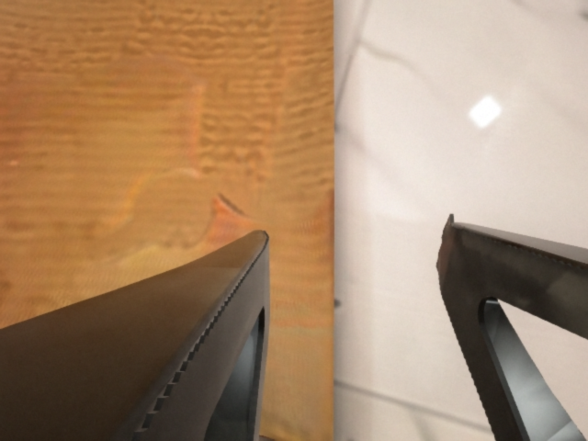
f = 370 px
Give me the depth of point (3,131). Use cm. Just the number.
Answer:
17.2
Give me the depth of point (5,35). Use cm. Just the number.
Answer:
18.8
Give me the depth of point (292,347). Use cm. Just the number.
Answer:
14.3
